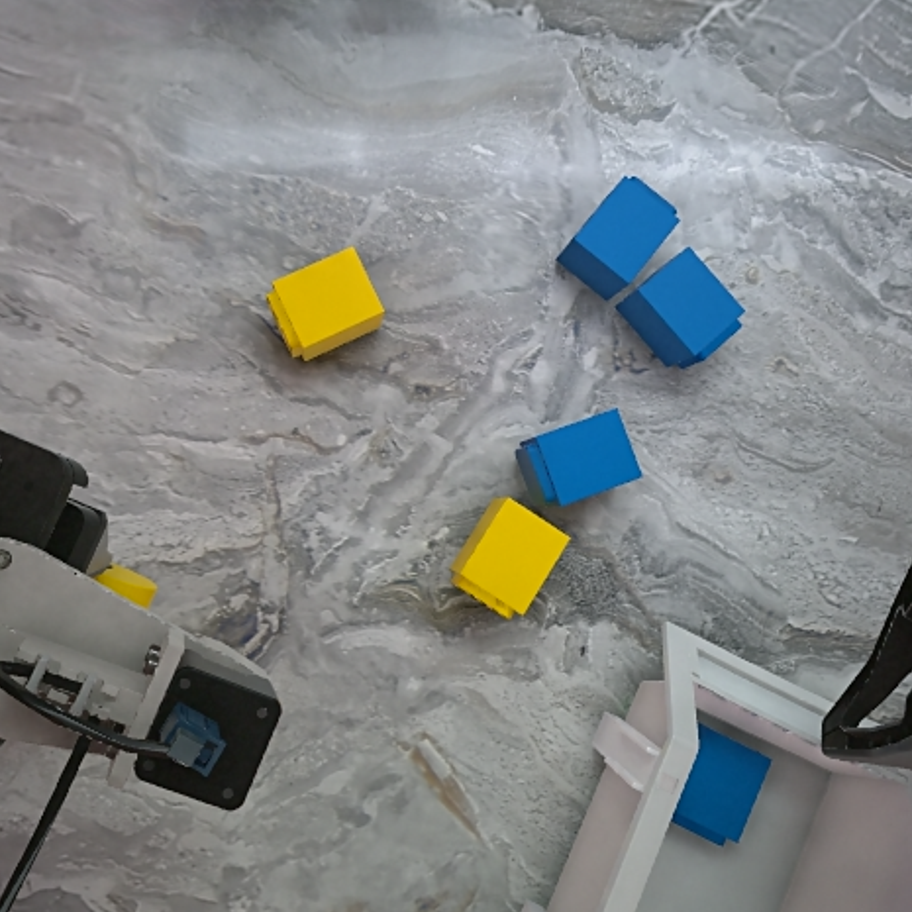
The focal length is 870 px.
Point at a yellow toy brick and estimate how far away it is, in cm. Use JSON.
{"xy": [514, 552], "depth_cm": 36.8}
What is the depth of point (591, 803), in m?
0.385
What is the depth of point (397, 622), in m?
0.393
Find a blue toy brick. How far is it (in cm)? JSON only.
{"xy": [683, 330], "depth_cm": 38.4}
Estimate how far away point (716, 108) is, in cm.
43.2
